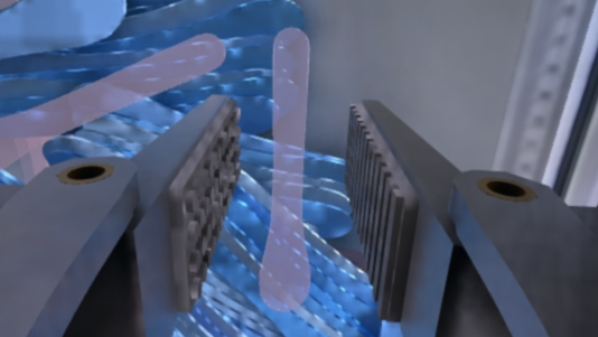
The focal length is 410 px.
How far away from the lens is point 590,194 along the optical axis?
0.563 feet

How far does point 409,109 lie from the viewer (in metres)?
0.168

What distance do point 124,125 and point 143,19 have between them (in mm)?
41

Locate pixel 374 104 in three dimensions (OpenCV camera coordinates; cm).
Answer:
(1.9, -1.6, 10.1)

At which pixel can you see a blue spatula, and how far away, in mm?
(67, 21), 136 mm

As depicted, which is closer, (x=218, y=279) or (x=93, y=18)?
(x=93, y=18)

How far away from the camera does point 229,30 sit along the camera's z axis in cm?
15.6

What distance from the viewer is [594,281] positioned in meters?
0.032

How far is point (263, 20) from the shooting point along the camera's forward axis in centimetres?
15.7

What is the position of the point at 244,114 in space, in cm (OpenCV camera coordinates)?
(-2.4, -2.4, 17.7)

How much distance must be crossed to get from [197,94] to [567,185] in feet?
0.511

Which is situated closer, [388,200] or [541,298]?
[541,298]

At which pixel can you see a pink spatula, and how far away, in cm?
[274, 286], 17.8 cm

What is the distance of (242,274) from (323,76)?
0.307 ft

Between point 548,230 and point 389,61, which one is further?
point 389,61

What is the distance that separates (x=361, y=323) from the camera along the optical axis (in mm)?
199

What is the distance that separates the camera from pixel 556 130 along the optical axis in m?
0.159

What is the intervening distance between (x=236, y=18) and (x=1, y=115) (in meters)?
0.098

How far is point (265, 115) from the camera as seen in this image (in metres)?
0.180
